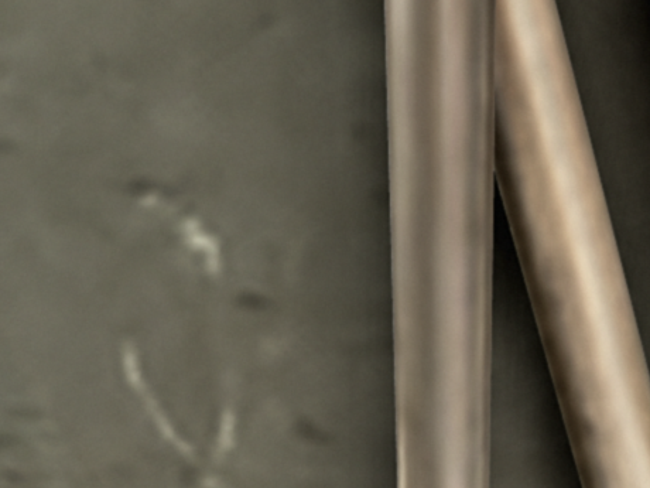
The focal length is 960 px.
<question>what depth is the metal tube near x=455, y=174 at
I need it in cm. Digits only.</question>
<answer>11.4</answer>
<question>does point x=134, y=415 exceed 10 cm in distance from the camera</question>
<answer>yes</answer>
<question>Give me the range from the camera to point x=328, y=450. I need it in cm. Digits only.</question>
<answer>15.9</answer>
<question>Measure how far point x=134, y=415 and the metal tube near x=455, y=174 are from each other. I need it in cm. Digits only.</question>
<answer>8.0</answer>
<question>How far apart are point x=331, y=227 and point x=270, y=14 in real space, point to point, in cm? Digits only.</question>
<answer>3.3</answer>
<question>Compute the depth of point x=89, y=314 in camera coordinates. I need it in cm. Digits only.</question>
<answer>16.3</answer>
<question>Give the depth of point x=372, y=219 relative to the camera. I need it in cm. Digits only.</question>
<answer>14.8</answer>
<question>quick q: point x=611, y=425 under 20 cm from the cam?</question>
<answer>yes</answer>
